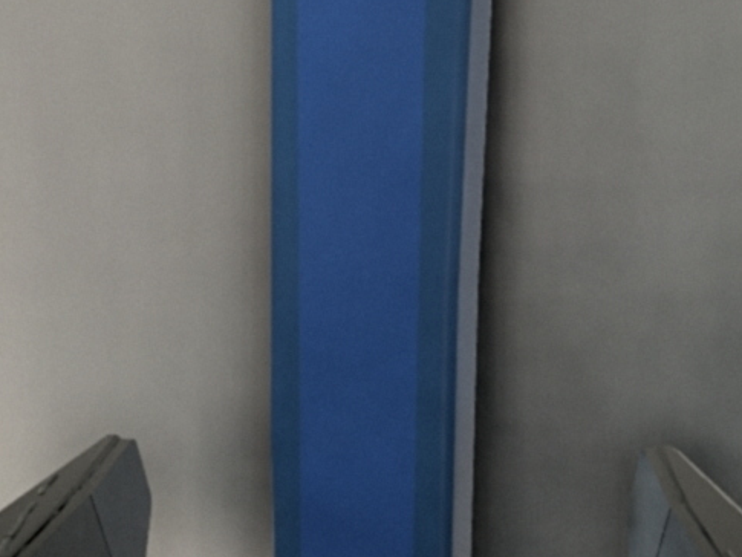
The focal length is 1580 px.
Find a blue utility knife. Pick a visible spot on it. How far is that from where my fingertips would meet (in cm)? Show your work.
Where the fingertips would meet: pixel (381, 427), depth ~ 14.5 cm
Blue utility knife: pixel (397, 530), depth ~ 15.2 cm
Ahead = object depth - fingertip depth = 15.2 - 14.5 = 0.7 cm
Right of the fingertips ~ 0.2 cm
Down from the fingertips ~ 1.0 cm
Total distance = sqrt(ahead**2 + right**2 + down**2) = sqrt(0.7**2 + 0.2**2 + 1.0**2) = 1.2 cm
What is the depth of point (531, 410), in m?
0.16
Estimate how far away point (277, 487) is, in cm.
15.4
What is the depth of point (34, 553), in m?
0.12
